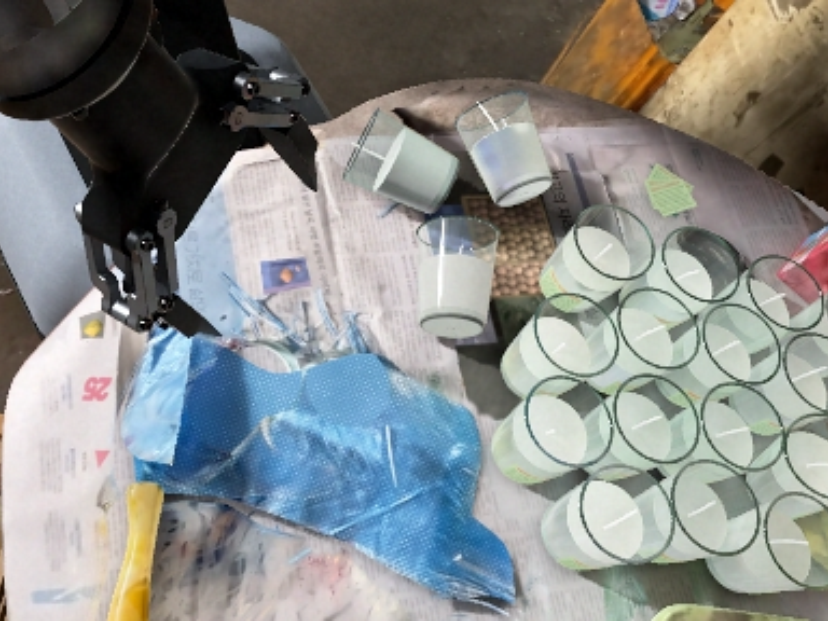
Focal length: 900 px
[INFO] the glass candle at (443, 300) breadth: 60 millimeters
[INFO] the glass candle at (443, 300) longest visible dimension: 101 millimeters
